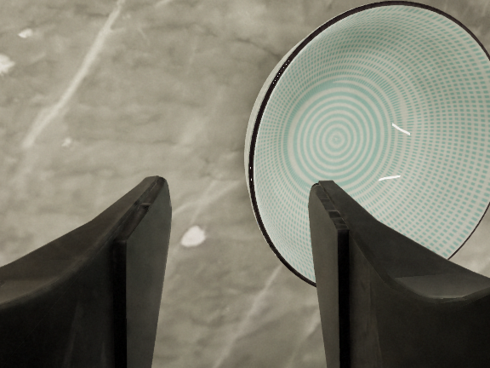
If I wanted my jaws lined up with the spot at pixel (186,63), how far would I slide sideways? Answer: left 2.5cm
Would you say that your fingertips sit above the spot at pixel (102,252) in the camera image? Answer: yes
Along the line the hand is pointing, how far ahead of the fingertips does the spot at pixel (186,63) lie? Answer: 9.0cm
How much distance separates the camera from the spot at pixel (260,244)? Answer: 26.5cm
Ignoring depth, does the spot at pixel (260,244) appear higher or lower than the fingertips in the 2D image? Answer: lower
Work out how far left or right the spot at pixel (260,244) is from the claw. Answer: right 0.5cm
